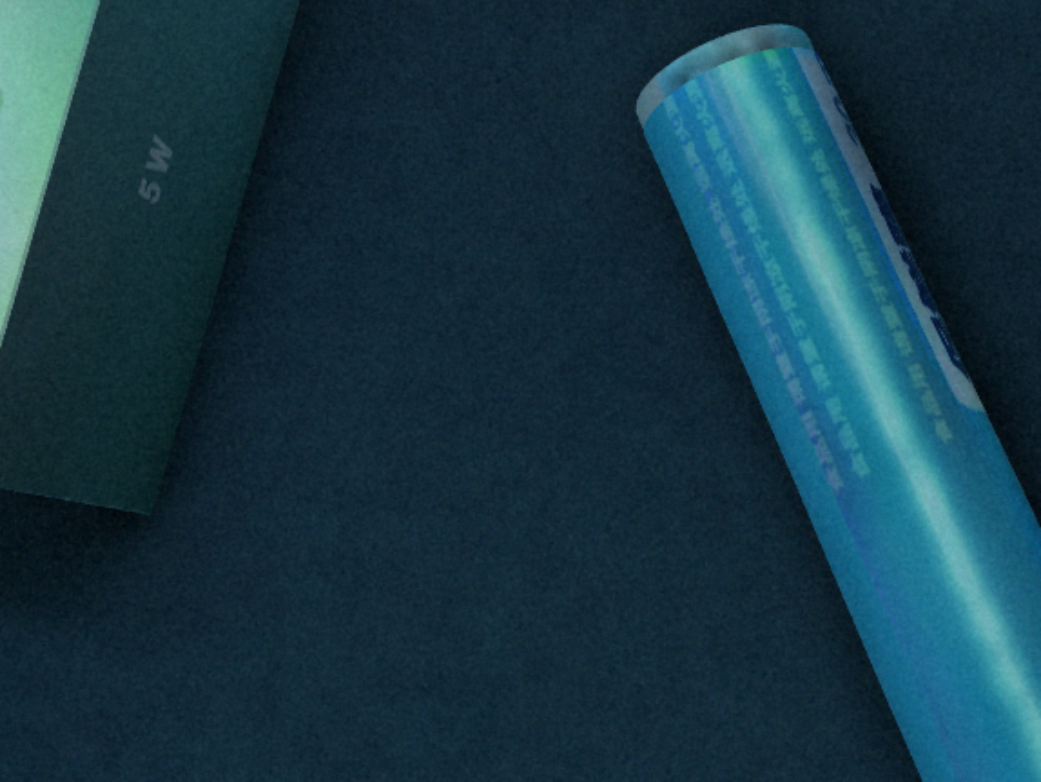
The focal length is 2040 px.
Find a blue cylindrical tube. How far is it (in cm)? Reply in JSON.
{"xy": [824, 309], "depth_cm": 44.0}
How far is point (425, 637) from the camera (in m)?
0.486
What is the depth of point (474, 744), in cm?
47.8
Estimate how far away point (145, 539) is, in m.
0.507
